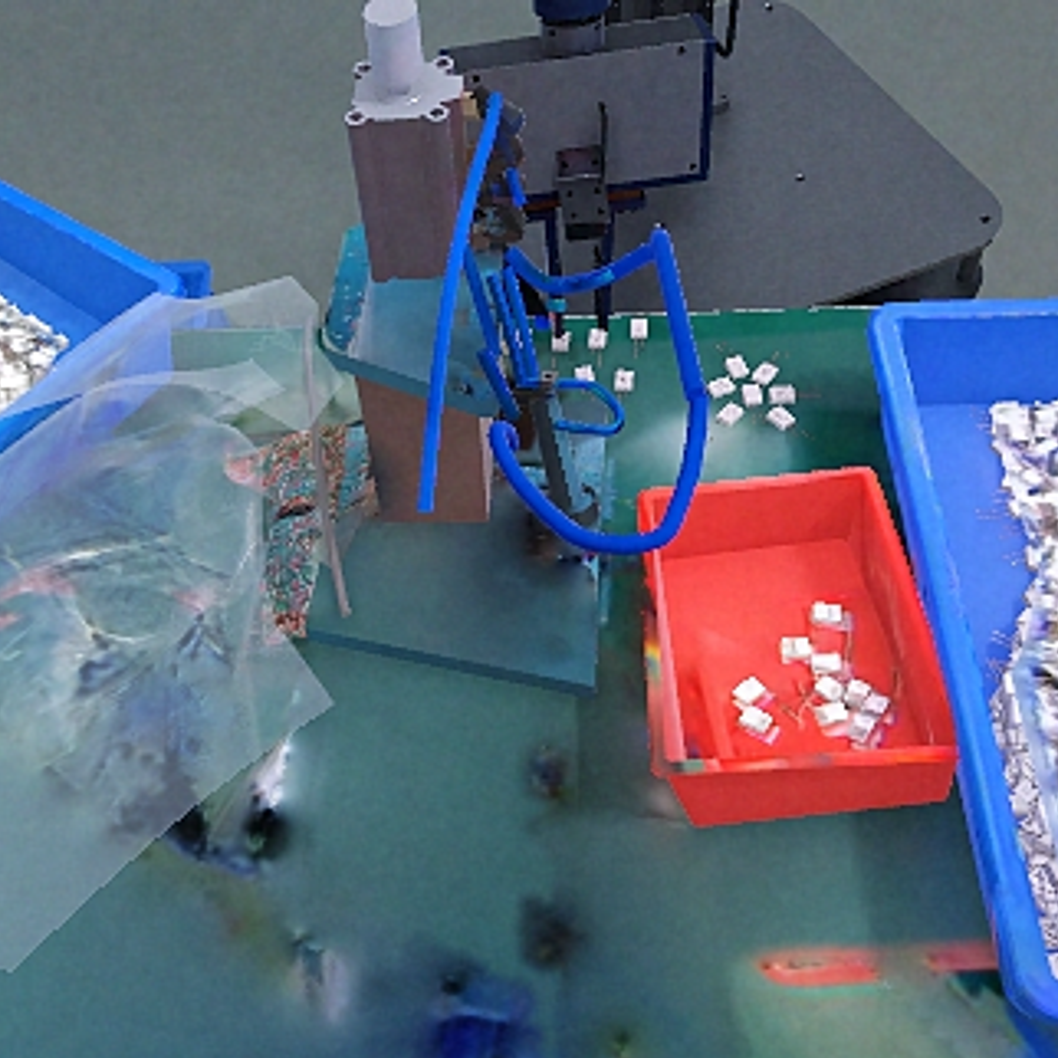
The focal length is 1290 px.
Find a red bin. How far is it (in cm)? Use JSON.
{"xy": [754, 586], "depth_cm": 76.6}
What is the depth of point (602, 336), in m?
0.893
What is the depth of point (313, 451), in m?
0.850
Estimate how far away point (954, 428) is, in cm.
81.4
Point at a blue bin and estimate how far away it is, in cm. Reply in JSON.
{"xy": [924, 405], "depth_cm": 82.7}
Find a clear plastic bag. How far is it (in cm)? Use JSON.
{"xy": [123, 652], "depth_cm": 69.7}
